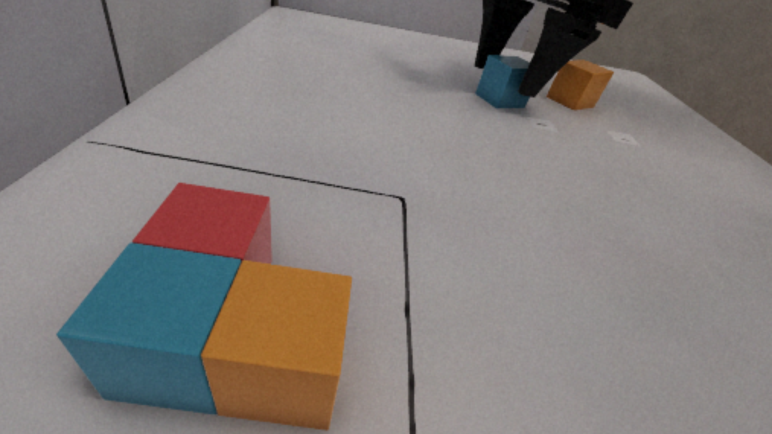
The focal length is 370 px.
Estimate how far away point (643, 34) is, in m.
1.121
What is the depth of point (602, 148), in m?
0.355
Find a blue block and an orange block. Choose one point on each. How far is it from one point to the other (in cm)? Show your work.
Blue block: at (160, 303), depth ≈ 11.5 cm
Orange block: at (582, 78), depth ≈ 40.5 cm
Difference in the image plane ≈ 37.2 cm
Depth difference = 40.5 - 11.5 = 29.0 cm
Straight-line distance = √(difference in the image plane² + depth difference²) = √(37.2² + 29.0²) = 47.2 cm
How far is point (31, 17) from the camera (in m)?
0.197
